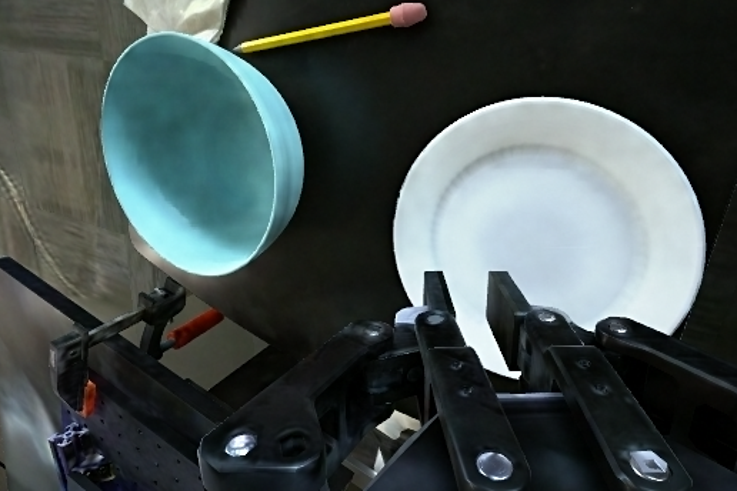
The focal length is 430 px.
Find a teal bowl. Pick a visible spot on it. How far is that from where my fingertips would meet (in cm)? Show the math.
Where the fingertips would meet: pixel (464, 292), depth ≈ 17.2 cm
Teal bowl: pixel (244, 164), depth ≈ 36.6 cm
Forward = object depth - fingertip depth = 36.6 - 17.2 = 19.4 cm
Right of the fingertips ≈ -15.5 cm
Down from the fingertips ≈ -8.3 cm
Distance = sqrt(forward^2 + right^2 + down^2) = sqrt(19.4^2 + (-15.5)^2 + (-8.3)^2) = 26.2 cm
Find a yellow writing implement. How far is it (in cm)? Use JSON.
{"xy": [416, 10], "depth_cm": 26.5}
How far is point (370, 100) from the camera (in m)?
0.31
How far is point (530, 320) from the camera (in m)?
0.12
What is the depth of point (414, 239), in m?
0.31
